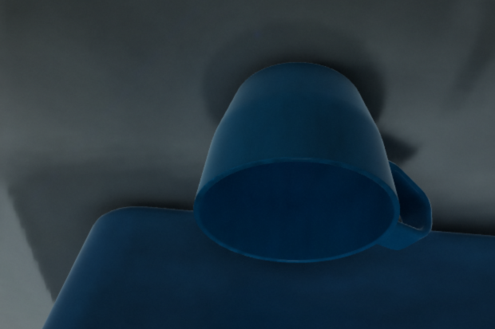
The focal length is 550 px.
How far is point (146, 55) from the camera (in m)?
0.15
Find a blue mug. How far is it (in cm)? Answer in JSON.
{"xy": [321, 192], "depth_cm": 18.1}
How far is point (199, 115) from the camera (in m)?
0.18
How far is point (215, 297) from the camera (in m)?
0.19
